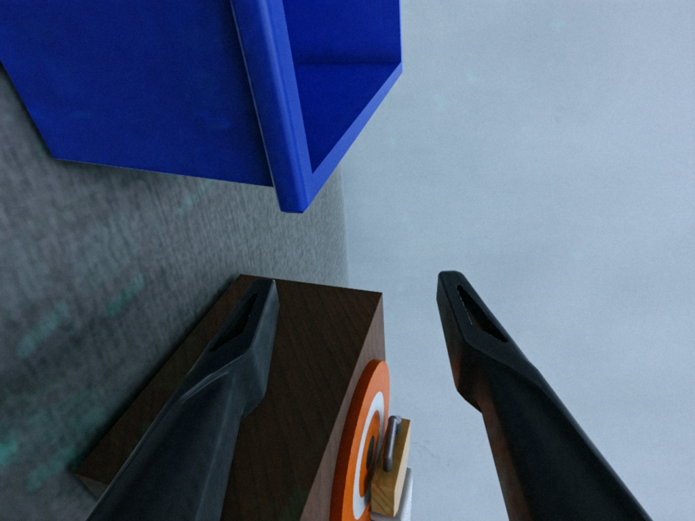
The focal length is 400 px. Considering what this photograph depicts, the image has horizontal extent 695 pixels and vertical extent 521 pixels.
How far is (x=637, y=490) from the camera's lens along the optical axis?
0.788m

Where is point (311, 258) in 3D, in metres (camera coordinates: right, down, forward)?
(-0.024, -0.002, 0.268)

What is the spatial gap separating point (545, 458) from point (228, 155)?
7.0cm

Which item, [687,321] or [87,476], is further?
[687,321]

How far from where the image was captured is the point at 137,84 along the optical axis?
7.1 cm

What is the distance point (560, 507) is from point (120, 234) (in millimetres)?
115

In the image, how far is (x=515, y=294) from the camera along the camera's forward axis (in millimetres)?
645

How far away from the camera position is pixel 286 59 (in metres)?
0.060

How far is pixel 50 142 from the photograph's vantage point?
3.45 inches

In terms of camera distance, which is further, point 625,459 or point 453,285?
point 625,459

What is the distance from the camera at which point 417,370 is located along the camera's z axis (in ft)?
2.538

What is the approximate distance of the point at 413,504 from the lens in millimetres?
987

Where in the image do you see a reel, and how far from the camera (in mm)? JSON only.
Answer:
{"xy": [396, 488], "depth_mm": 131}

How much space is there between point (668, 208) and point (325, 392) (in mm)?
608

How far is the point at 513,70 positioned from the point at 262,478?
54.2 centimetres

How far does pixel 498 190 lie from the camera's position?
57.2 centimetres

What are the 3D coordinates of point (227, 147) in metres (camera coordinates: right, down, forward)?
(-0.022, -0.020, 0.073)
